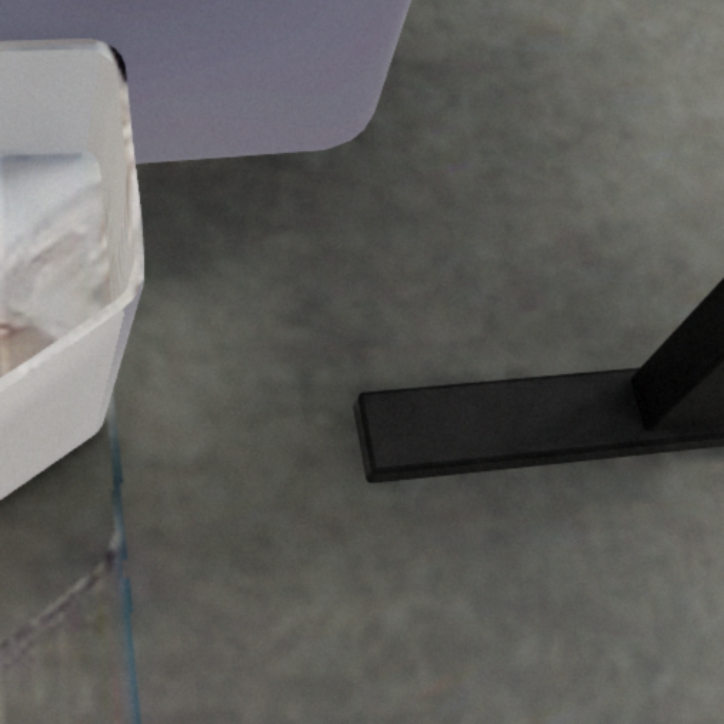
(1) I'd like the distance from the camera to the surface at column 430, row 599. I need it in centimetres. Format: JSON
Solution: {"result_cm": 98.1}
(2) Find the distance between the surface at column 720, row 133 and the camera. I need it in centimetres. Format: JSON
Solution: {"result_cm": 122.6}
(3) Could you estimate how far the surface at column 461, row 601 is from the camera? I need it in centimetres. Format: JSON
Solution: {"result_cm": 98.5}
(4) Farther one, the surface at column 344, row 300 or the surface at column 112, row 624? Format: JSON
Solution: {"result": "surface at column 344, row 300"}
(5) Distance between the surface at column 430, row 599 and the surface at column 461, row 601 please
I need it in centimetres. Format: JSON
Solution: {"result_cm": 2.5}
